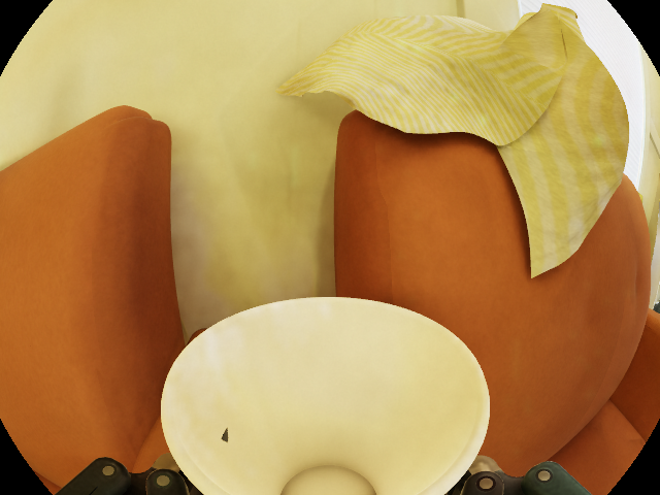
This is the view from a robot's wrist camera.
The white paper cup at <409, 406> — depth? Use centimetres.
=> 8.5 centimetres.
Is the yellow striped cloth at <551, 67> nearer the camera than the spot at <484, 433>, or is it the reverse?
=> The spot at <484, 433>.
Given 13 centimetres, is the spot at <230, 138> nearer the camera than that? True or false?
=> False.
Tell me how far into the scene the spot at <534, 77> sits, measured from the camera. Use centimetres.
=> 10.9 centimetres.
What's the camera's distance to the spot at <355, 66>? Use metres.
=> 0.123 metres.
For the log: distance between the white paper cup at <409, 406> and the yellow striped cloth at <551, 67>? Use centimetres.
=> 22.7 centimetres.
